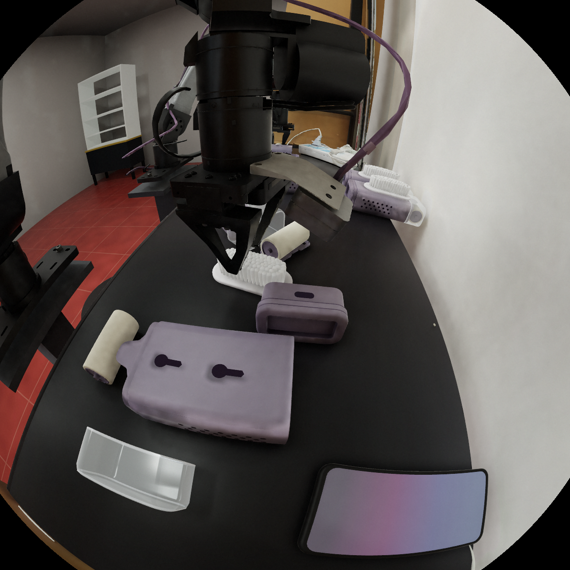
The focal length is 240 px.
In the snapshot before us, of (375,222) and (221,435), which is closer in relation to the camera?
(221,435)

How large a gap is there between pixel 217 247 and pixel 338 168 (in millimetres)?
573

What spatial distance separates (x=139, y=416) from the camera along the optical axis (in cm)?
14.1

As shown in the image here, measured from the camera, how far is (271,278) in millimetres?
237

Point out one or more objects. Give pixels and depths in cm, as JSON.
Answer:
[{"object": "purple perforated housing", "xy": [395, 210], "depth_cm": 38.4}, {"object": "cream lint roller", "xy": [100, 366], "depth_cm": 14.0}, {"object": "phone", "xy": [348, 495], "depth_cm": 10.7}, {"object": "clear plastic container", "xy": [165, 479], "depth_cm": 8.5}, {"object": "brush", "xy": [377, 181], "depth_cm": 37.9}, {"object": "purple end cap", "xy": [276, 314], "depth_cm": 18.1}]

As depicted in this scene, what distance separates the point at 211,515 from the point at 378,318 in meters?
0.225

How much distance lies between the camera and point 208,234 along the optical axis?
0.643 ft

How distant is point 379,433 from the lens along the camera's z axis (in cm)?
14.7

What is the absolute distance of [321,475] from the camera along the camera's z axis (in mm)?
118

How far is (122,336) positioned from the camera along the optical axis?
6.59 inches

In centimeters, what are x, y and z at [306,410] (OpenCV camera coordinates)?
(1.6, 9.3, 16.1)

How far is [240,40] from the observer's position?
91 mm

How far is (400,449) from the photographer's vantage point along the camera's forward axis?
13.6 centimetres

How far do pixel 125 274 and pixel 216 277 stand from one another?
4.99 inches

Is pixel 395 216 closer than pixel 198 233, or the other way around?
pixel 198 233

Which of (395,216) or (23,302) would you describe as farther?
(395,216)

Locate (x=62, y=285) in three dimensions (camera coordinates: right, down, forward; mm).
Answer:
(-298, 0, 223)

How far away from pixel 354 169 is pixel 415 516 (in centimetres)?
77.4
